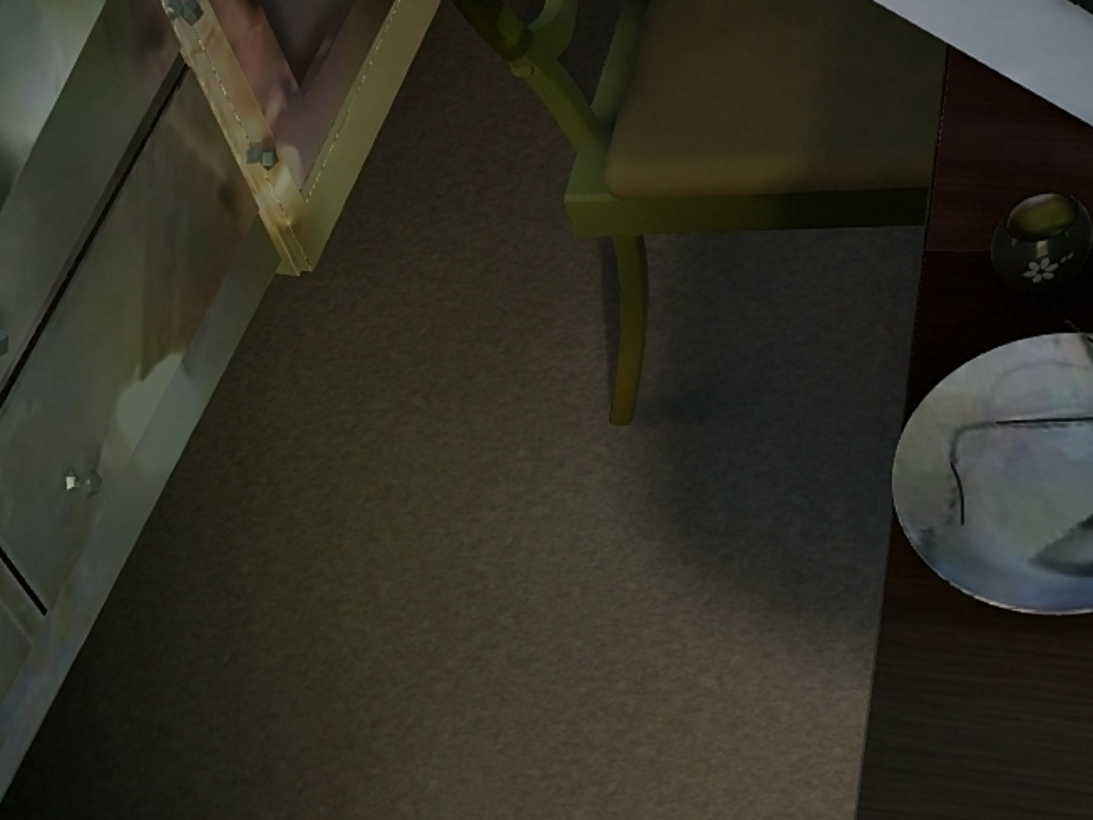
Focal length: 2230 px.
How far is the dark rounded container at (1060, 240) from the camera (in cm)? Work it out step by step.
True size ~ 6.8 cm
Edges: (992, 240), (1092, 240)
Size in pixels = 1092 - 992 = 100 px
Depth = focal length * true size / size in pixels = 2230 * 6.8 / 100 = 151.6 cm
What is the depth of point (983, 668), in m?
1.42
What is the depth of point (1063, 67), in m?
1.64
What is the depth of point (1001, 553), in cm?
145.2
